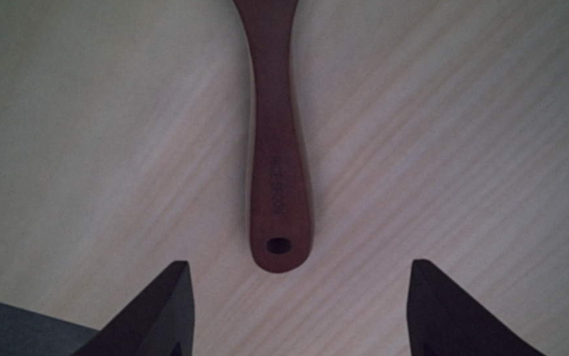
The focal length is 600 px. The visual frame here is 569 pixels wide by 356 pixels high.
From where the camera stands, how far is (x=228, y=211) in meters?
0.213

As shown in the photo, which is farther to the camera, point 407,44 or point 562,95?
point 562,95

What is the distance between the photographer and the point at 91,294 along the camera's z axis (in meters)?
0.231

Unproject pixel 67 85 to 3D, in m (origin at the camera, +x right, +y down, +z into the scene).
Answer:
(-0.062, -0.027, 0.172)

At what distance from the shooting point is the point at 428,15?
173 mm

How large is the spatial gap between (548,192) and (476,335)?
16.8 cm

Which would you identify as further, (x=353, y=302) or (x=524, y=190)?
(x=353, y=302)

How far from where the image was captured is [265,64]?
6.22 inches

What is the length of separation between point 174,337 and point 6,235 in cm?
13.4

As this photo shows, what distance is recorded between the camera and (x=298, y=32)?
0.171m

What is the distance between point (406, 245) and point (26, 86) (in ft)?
0.488

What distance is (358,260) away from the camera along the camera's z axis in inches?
9.45

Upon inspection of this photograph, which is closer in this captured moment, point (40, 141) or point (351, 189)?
point (40, 141)

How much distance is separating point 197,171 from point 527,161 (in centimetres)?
11.7

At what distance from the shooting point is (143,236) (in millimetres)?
215

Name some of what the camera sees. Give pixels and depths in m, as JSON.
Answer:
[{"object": "brown wooden spoon", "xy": [280, 153], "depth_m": 0.180}]

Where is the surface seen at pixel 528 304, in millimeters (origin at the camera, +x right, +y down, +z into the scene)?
(111, 57, 277)

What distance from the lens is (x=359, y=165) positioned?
20.7cm
